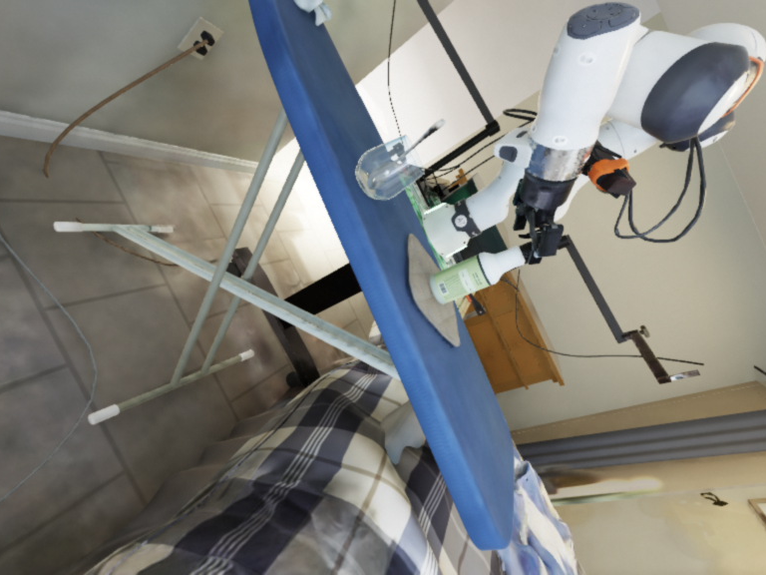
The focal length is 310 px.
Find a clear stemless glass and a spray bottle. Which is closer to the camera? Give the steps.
Clear stemless glass: at (382, 175), depth: about 51.1 cm
Spray bottle: at (457, 287), depth: about 61.9 cm
Compare the depths: 51.1 < 61.9
Answer: clear stemless glass
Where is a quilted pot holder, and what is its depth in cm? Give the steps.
Location: (443, 325)
Edge pixels: (407, 238), (451, 343)
Span in pixels = sqrt((451 - 407)^2 + (343 - 238)^2) = 114 px
Physical span: about 22.9 cm
Depth = focal length * physical span / span in pixels = 310 * 22.9 / 114 = 62.3 cm
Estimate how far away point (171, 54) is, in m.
0.886
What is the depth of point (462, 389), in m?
0.601
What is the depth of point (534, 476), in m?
0.980
